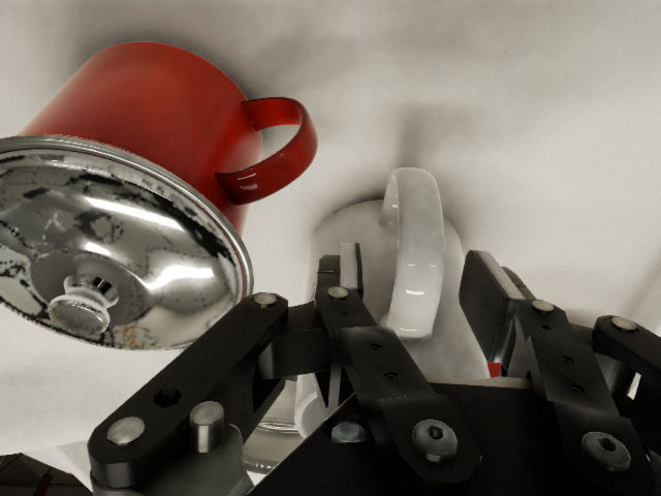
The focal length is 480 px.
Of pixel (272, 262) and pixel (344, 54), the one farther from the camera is pixel (272, 262).
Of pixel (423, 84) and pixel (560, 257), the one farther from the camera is pixel (560, 257).
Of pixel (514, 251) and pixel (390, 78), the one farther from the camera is pixel (514, 251).
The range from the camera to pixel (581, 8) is 0.169 m.
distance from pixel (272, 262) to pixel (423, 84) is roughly 0.129 m
